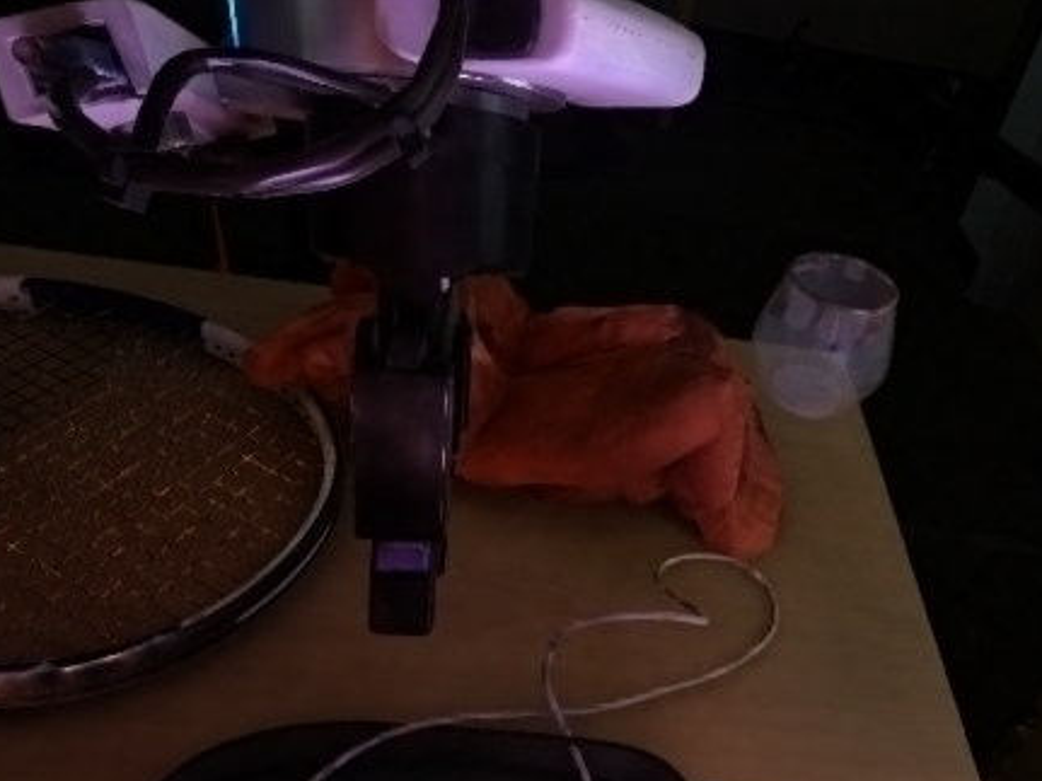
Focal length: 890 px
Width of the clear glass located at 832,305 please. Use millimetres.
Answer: 94
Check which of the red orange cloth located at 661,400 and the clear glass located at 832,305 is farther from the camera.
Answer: clear glass
